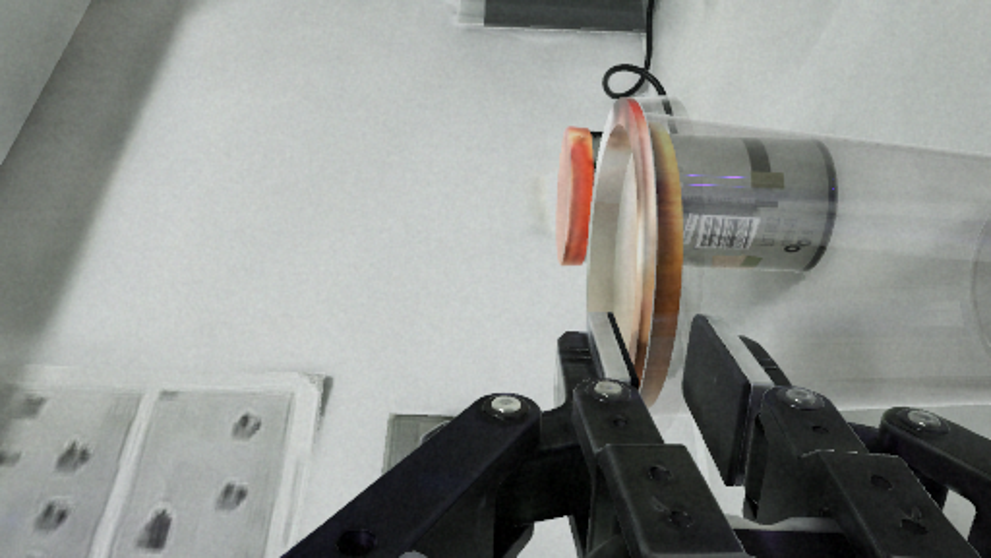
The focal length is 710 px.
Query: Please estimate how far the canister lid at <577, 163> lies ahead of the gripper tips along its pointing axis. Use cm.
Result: 19.8 centimetres.
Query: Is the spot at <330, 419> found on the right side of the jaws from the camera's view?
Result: No.
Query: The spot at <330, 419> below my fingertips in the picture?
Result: Yes.
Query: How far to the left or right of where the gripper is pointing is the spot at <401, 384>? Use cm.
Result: Left 11.5 centimetres.
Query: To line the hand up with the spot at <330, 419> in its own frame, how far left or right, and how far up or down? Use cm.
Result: Left 17.0 centimetres and down 22.4 centimetres.
